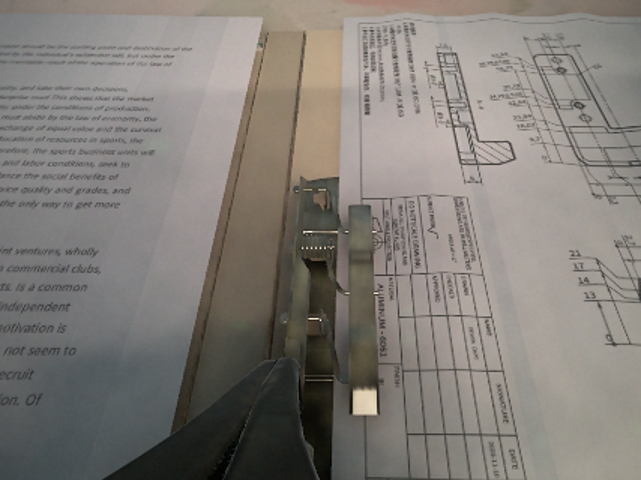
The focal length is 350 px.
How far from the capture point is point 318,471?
0.087 metres

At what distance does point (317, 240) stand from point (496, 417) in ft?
0.224

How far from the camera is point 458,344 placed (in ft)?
0.312

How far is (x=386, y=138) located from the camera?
0.140 metres

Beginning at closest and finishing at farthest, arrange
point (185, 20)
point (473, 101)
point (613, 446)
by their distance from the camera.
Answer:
1. point (613, 446)
2. point (473, 101)
3. point (185, 20)

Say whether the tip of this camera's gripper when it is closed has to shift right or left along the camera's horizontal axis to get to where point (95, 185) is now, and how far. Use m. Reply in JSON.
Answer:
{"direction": "left", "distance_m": 0.074}

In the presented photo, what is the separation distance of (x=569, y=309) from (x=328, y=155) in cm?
10.0

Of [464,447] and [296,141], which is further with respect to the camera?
[296,141]

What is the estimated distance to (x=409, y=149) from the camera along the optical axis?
13.5 cm

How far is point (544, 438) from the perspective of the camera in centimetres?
8.3

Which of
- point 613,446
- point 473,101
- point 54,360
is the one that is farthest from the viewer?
point 473,101

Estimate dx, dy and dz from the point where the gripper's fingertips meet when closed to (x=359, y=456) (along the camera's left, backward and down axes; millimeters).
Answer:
(-19, 0, 20)

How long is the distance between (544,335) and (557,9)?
0.663 feet

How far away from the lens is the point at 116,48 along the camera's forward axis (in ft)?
0.593

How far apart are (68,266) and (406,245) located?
10.9 cm

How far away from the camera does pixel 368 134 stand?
0.142m

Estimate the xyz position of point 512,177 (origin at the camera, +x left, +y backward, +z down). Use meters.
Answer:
(-0.072, -0.126, -0.023)

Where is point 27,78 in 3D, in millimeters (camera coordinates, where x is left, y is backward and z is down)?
(133, -170, -74)

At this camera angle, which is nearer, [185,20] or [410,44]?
[410,44]

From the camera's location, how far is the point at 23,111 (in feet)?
0.520

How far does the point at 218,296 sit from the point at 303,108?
91 mm

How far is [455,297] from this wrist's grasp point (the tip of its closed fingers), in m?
0.055

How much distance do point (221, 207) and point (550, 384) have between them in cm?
11.9

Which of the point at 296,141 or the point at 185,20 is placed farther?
the point at 185,20

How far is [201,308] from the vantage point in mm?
113

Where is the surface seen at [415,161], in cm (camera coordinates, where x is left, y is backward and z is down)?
(-3.7, -13.1, -3.0)

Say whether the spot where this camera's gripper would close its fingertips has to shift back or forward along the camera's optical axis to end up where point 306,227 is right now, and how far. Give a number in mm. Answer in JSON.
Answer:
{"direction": "forward", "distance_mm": 38}
